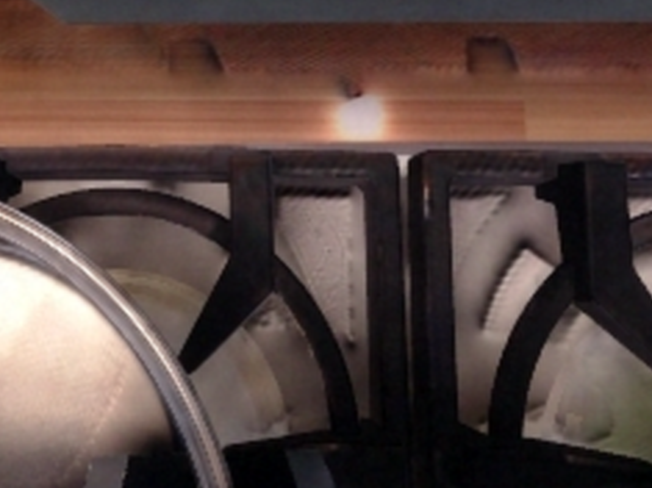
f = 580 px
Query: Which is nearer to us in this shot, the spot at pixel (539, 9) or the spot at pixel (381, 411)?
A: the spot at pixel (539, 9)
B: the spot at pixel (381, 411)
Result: A
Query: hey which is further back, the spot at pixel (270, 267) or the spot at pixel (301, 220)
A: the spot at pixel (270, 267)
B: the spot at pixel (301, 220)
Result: B
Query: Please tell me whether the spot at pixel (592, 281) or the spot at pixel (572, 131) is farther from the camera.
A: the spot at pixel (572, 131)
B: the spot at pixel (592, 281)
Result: A
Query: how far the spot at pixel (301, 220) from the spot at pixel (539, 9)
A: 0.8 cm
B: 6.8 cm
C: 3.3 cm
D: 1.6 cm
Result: B
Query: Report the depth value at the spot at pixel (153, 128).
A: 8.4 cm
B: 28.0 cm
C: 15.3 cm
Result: C
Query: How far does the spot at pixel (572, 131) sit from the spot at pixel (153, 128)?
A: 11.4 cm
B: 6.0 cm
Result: A
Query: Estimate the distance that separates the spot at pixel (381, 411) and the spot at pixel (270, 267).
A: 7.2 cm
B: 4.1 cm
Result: B
